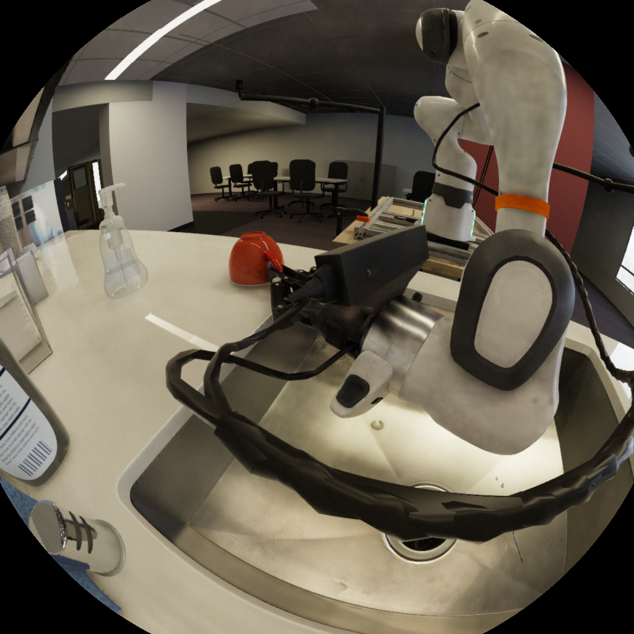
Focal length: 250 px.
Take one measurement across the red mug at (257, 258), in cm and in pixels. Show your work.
Real size ≈ 8.4 cm
Opposite edges: (229, 258), (284, 258)
Size in the image = 284 - 229 = 55 px
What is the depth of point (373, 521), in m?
0.029
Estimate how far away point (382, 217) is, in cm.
77.2
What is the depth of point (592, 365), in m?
0.241
